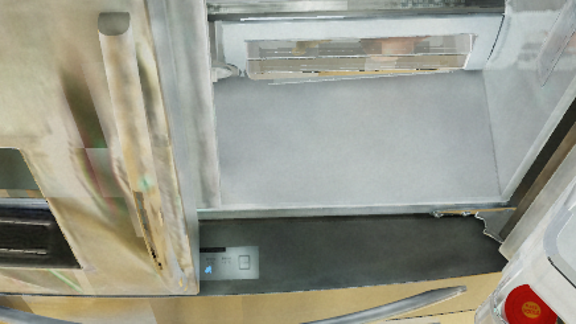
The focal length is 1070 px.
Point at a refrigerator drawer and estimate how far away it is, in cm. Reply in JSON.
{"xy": [411, 52], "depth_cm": 151.5}
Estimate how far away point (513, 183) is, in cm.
145.6
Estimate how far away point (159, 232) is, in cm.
101.8
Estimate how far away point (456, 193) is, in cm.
152.0
